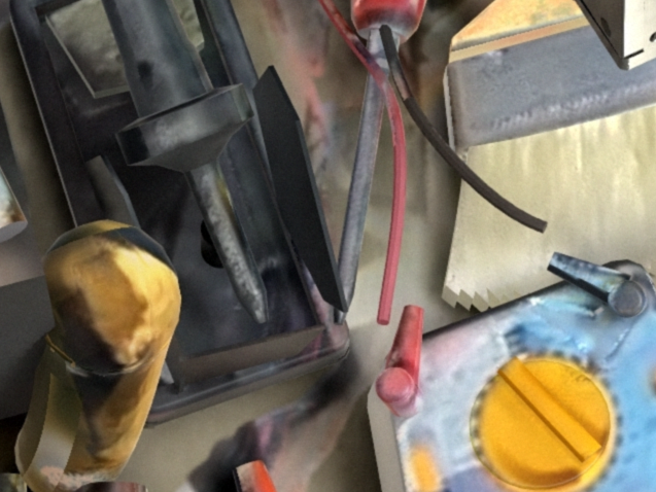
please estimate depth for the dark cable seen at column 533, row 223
101.9 centimetres
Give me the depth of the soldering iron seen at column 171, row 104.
102.0 centimetres
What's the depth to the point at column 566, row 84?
107.9 centimetres
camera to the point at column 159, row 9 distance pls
102.1 centimetres
